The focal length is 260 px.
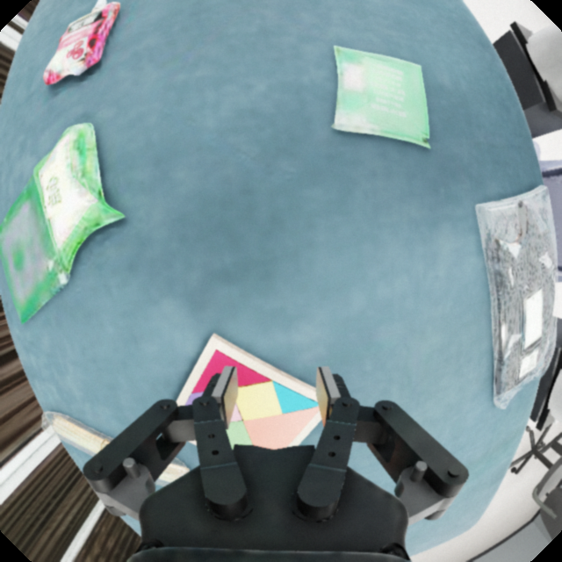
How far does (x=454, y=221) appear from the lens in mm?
187

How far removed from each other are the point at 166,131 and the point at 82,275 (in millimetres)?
149

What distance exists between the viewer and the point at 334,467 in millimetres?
66

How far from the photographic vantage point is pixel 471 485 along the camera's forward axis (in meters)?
0.245

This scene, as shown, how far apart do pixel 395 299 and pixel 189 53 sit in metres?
0.288

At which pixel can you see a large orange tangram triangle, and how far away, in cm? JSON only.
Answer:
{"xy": [274, 432], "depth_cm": 20.5}

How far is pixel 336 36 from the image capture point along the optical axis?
160mm

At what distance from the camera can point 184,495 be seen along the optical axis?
5.7cm

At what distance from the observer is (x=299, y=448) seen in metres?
0.084

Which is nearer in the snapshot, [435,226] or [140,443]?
[140,443]

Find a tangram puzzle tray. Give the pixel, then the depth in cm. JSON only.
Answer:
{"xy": [214, 343], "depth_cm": 19.2}

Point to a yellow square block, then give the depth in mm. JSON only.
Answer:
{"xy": [248, 402], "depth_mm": 200}

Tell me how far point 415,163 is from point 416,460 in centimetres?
20.6

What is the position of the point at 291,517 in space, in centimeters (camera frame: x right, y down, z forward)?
(0.3, 6.7, 5.2)

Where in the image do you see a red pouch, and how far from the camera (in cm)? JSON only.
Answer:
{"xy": [80, 66], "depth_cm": 14.1}

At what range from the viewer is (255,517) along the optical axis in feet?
0.170

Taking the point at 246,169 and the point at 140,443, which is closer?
the point at 140,443

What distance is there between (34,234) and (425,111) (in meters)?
0.394

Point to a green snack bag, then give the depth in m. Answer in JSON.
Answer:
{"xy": [32, 251], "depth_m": 0.181}

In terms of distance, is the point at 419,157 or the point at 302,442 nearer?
the point at 419,157

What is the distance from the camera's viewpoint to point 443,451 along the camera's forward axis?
2.69 inches

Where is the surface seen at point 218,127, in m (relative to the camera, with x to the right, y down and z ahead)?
(-0.049, -0.120, 0.175)

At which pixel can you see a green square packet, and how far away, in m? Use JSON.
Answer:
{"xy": [400, 103], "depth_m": 0.166}
